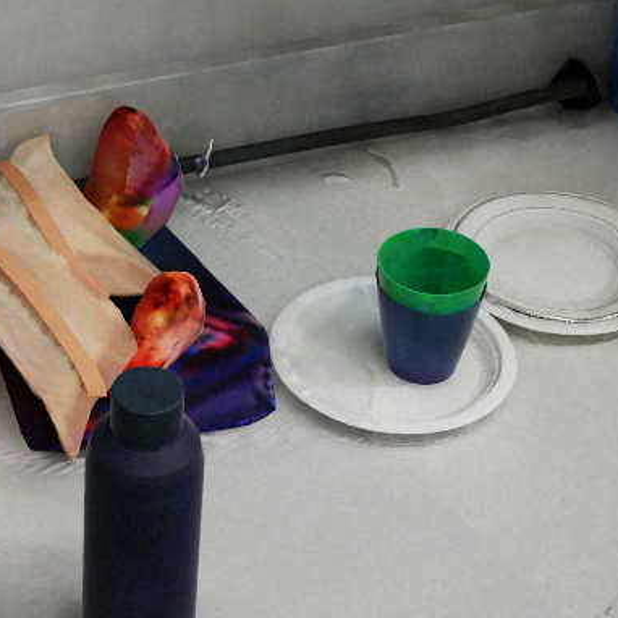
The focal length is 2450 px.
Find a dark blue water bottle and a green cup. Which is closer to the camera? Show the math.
Dark blue water bottle: at (167, 487), depth ~ 146.8 cm
Green cup: at (444, 282), depth ~ 180.4 cm
Comparison: 146.8 < 180.4
Answer: dark blue water bottle
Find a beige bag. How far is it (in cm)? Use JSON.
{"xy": [76, 342], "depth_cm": 175.3}
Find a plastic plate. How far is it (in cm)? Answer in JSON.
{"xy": [591, 272], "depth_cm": 189.6}
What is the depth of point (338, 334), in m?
1.840
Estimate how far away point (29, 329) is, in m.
1.761
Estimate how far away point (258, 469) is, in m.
1.727
